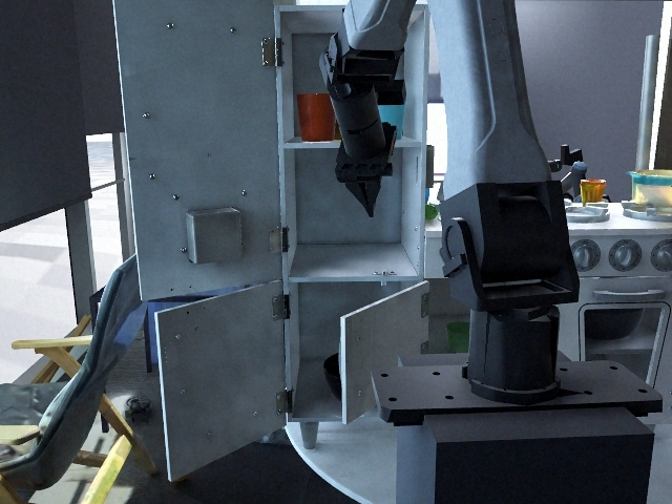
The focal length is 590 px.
distance the lounge chair near (32, 455) and the spot at (488, 321)
Reply in plain English.
Answer: The actual distance between the lounge chair near (32, 455) and the spot at (488, 321) is close to 64.9 in.
So how far away from us is the lounge chair near (32, 455) in this picture? Reply in plain English.
Answer: The lounge chair near (32, 455) lies at roughly 65.0 in from the camera.
Let me know the depth of the spot at (252, 372). Reply in plain English.
Answer: The spot at (252, 372) sits 41.9 in from the camera.
Less than 30 in between the lens and the small orange-yellow cup near (595, 194)? Answer yes or no.
Answer: No.
Compute the norm of the vector from the spot at (483, 68) to the small orange-yellow cup near (595, 194). Reply in plain English.
Answer: Measured in 3D, the distance from the spot at (483, 68) to the small orange-yellow cup near (595, 194) is 37.4 in.
Give the depth of the spot at (483, 68) relative to the camera. Reply in plain English.
Answer: As far as I can tell, the spot at (483, 68) is 16.6 in from the camera.
Order the spot at (355, 41) and the spot at (488, 321) by distance to the camera: which is closest? Reply in plain English.
Answer: Of the spot at (488, 321) and the spot at (355, 41), the one nearer the lens is the spot at (488, 321).
What's the 3D distance the spot at (486, 415) to the spot at (362, 28)? Reply in plain English.
Answer: The spot at (486, 415) and the spot at (362, 28) sit about 16.9 in from each other.
